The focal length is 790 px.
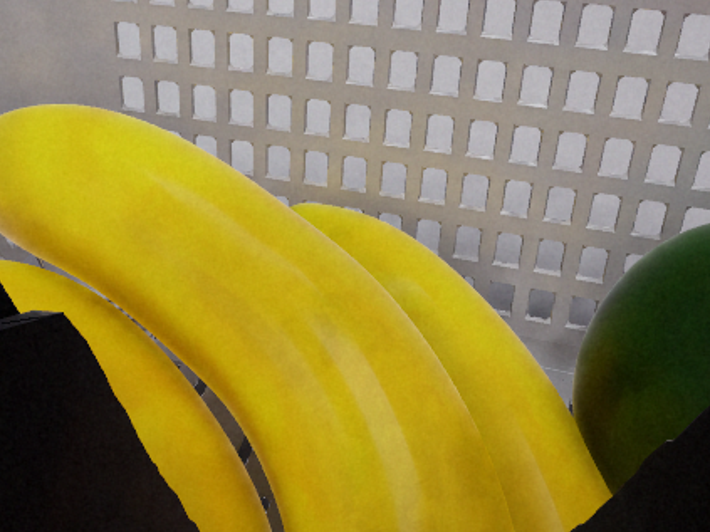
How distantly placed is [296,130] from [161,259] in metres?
0.072

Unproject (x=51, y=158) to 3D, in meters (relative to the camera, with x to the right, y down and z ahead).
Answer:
(-0.061, -0.021, 0.157)

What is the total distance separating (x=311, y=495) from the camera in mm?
123

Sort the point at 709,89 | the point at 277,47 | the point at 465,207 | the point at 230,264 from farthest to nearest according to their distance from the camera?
1. the point at 277,47
2. the point at 465,207
3. the point at 709,89
4. the point at 230,264

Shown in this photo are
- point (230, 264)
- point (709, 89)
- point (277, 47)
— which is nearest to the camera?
point (230, 264)

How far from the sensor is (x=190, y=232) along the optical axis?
0.473 ft

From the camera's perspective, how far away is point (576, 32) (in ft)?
0.579

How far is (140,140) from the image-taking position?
157mm

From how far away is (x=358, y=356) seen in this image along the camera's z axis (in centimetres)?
13.0

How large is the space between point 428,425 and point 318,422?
18 millimetres

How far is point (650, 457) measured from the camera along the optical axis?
0.069 metres

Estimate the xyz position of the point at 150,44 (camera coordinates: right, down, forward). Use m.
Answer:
(-0.053, -0.057, 0.205)

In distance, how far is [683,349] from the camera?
137 millimetres

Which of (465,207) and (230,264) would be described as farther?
(465,207)

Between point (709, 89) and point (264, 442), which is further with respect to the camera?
point (709, 89)

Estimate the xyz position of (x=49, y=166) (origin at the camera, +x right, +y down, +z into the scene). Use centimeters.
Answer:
(-6.1, -2.0, 15.7)

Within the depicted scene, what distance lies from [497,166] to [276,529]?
10.0 cm

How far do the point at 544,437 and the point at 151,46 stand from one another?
0.137m

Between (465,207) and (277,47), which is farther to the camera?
(277,47)

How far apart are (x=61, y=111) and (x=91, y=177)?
0.071ft

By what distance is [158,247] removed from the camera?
14.5cm

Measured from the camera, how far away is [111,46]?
208mm

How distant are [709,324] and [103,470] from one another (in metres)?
0.111
